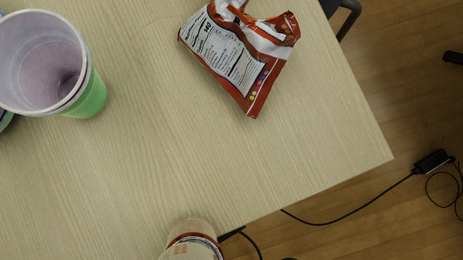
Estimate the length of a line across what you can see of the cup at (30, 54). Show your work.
Actual size ~ 9.2 cm
Opposite edges: (21, 9), (42, 113)
Size in the image = sqrt((42 - 21)**2 + (113 - 9)**2) = 106 px
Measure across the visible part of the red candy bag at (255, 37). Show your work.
Actual size ~ 9.9 cm
Opposite edges: (214, 76), (282, 13)
Size in the image = sqrt((282 - 214)**2 + (76 - 13)**2) = 93 px
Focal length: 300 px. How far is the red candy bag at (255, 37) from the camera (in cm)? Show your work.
Depth = focal length * actual size / size in the image = 300 * 9.9 / 93 = 31.9 cm
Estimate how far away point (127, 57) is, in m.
0.385
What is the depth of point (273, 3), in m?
0.392
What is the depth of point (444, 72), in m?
1.119
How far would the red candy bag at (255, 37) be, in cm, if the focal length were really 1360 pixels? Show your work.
Depth = focal length * actual size / size in the image = 1360 * 9.9 / 93 = 144.8 cm
